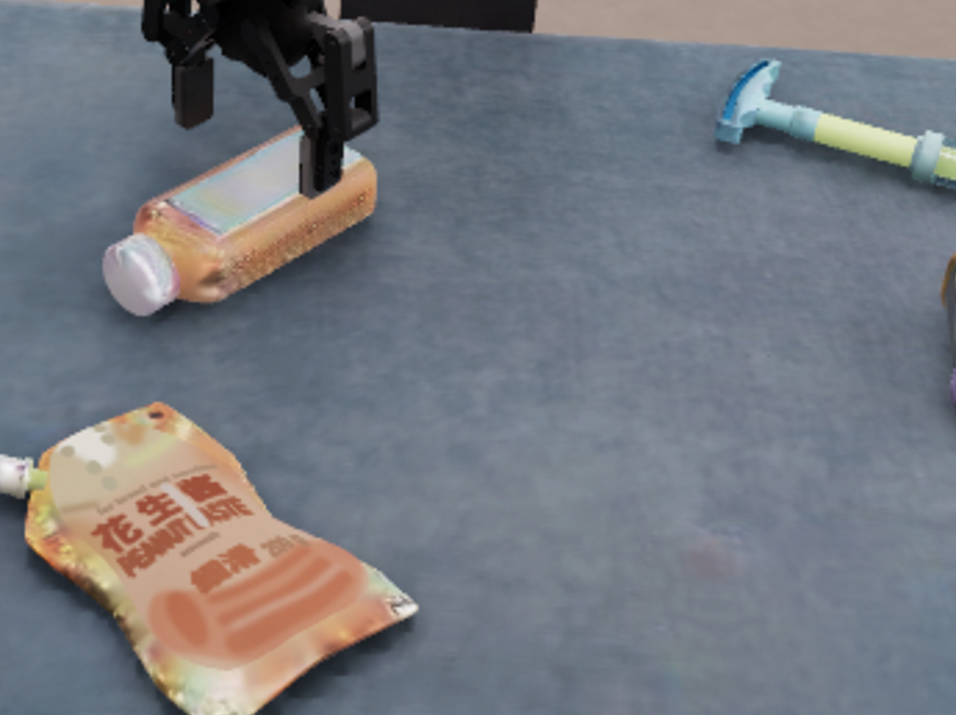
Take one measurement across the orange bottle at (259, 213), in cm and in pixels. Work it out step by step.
Physical span ≈ 6.6 cm
Endpoints: (231, 158), (285, 263)
Span in pixels = √((285 - 231)² + (263 - 158)²) = 118 px
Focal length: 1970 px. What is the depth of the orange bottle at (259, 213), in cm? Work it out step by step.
Depth = focal length · physical span / span in pixels = 1970 · 6.6 / 118 = 110.2 cm
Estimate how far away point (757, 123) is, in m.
1.20
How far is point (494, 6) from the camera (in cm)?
140.6
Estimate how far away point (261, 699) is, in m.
0.79
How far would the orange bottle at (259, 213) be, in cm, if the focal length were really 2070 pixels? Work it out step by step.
Depth = focal length · physical span / span in pixels = 2070 · 6.6 / 118 = 115.8 cm
